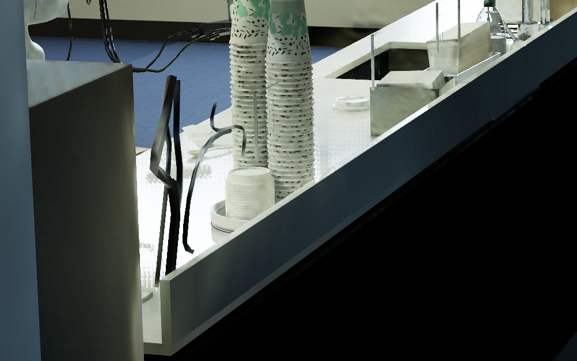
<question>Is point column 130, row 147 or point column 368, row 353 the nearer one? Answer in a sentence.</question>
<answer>Of point column 130, row 147 and point column 368, row 353, the camera is closer to point column 130, row 147.</answer>
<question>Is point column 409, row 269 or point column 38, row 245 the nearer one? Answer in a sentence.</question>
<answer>Of point column 409, row 269 and point column 38, row 245, the camera is closer to point column 38, row 245.</answer>
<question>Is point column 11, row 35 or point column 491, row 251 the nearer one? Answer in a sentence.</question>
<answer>Of point column 11, row 35 and point column 491, row 251, the camera is closer to point column 11, row 35.</answer>
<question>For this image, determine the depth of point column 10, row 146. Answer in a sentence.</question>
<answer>Measured from the camera, point column 10, row 146 is 3.09 m away.</answer>
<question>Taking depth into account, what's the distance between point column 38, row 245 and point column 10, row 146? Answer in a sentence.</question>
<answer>Point column 38, row 245 and point column 10, row 146 sit about 0.22 m from each other.</answer>
